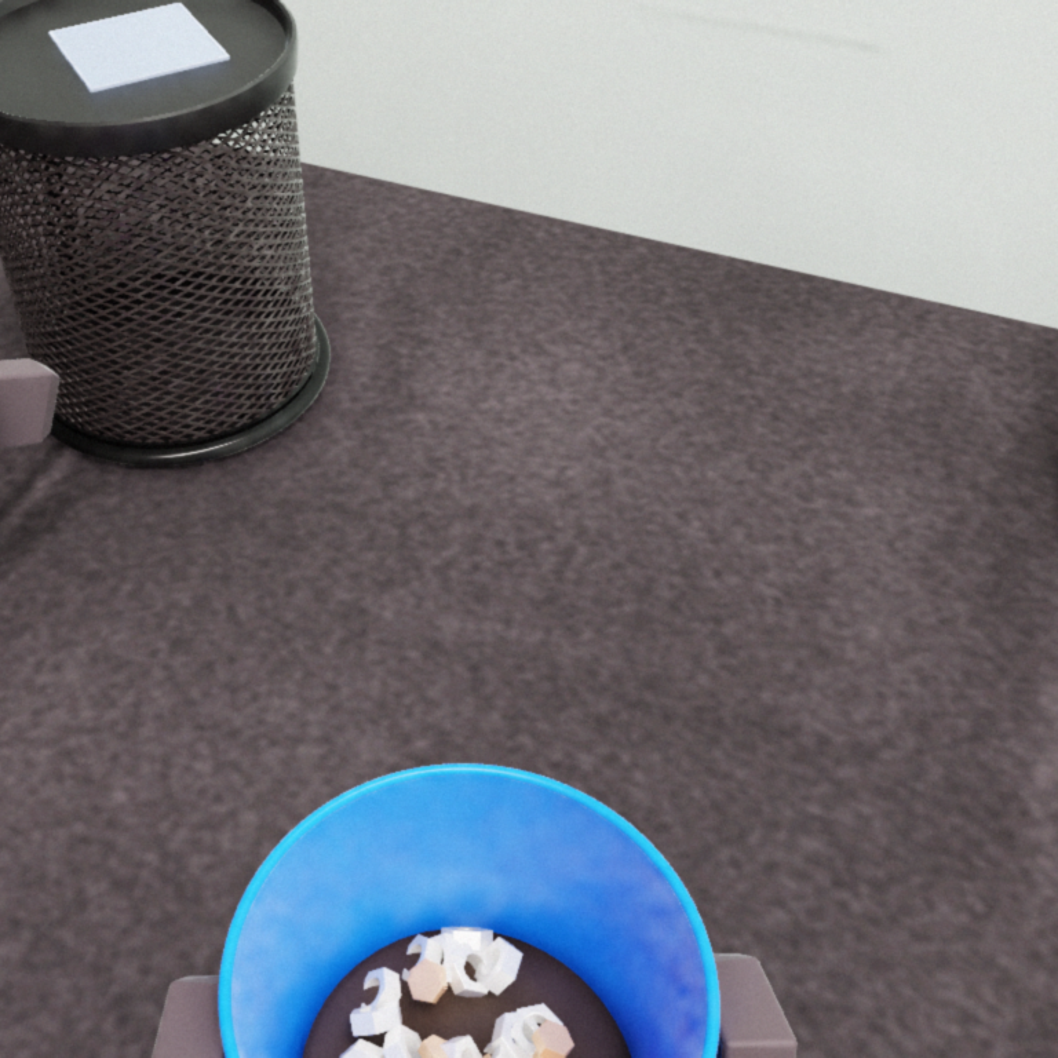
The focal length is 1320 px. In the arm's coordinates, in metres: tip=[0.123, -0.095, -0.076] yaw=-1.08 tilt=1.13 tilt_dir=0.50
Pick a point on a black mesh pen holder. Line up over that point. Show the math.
Black mesh pen holder: at (178, 65)
Spot straight below the gripper: (461, 1049)
Gap right in the picture ≈ -0.053 m
Gap up in the picture ≈ 0.221 m
Picture right, in the arm's axes = (cos(yaw), sin(yaw)) = (cos(-1.08), sin(-1.08)) = (0.471, -0.882)
Picture up, in the arm's axes = (-sin(yaw), cos(yaw)) = (0.882, 0.471)
Move = gap right × picture right + gap up × picture up = -0.053 × (0.471, -0.882) + 0.221 × (0.882, 0.471) = (0.170, 0.151) m
Target = tip + move = (0.123, -0.095) + (0.170, 0.151) = (0.293, 0.056) m
Distance to move = √(0.170² + 0.151²) = 0.227 m
Already lined up (within 0.02 m)? 0.227 ≥ 0.02, so no
